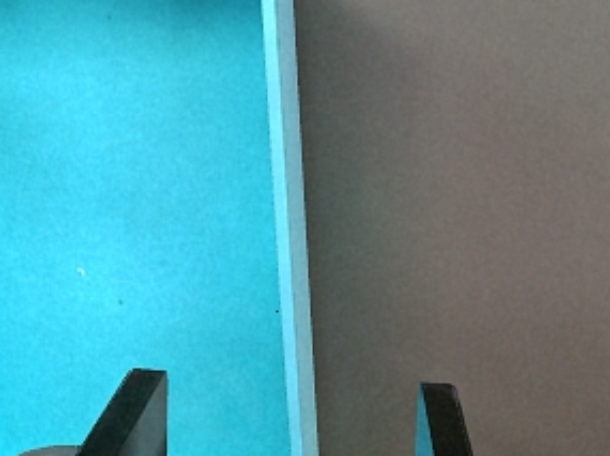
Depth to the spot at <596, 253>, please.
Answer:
357 millimetres, roughly.
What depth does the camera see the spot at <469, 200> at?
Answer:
About 359 millimetres.
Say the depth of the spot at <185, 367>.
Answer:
395 millimetres or so.
